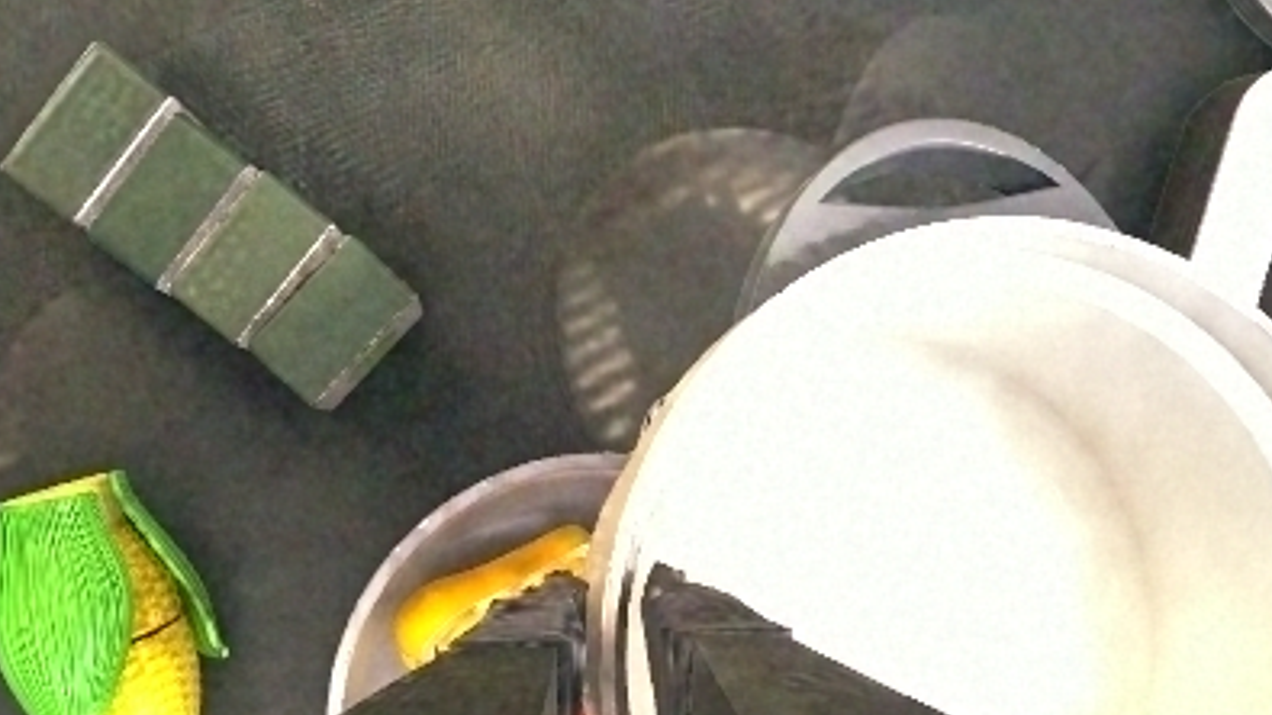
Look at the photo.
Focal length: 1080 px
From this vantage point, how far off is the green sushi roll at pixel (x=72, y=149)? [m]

0.248m.

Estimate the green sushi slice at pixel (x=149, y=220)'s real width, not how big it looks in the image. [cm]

I'd say 2.3cm.

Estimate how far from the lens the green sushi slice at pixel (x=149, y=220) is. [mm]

Estimated at 250mm.

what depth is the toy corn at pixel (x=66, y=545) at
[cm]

Approximately 24.9cm.

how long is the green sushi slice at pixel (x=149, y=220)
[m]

Around 0.036m long.

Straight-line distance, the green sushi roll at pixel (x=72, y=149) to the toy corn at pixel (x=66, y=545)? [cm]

Straight line: 9.1cm.

